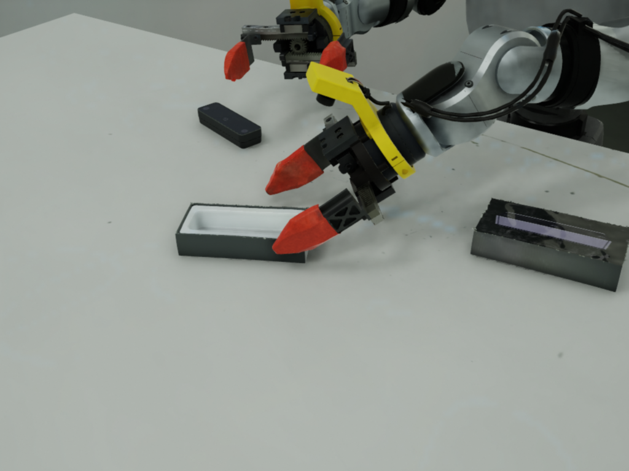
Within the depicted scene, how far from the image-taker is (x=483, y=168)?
2.300 feet

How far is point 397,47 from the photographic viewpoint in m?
2.227

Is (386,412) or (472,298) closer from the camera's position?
(386,412)

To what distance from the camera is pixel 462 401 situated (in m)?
0.457

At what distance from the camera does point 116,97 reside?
86.3cm

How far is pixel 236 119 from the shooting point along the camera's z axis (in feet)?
2.515

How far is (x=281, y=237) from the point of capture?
555mm

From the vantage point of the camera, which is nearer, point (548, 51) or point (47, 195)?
point (548, 51)

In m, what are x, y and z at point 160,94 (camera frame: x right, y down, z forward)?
(-0.186, -0.171, 0.869)

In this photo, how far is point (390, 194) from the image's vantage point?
1.917 ft

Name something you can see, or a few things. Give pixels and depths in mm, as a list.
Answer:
- black rectangular box (535, 232): 564 mm

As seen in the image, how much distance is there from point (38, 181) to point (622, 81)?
535 millimetres

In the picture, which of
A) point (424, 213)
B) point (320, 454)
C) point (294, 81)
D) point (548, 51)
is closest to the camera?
point (320, 454)

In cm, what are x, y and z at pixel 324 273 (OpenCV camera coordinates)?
(0.8, 3.0, 56.9)

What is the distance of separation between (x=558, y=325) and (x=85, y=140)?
1.704ft

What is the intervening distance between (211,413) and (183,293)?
0.125 meters

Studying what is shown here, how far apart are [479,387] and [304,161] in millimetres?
257

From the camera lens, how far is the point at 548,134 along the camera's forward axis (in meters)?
0.757
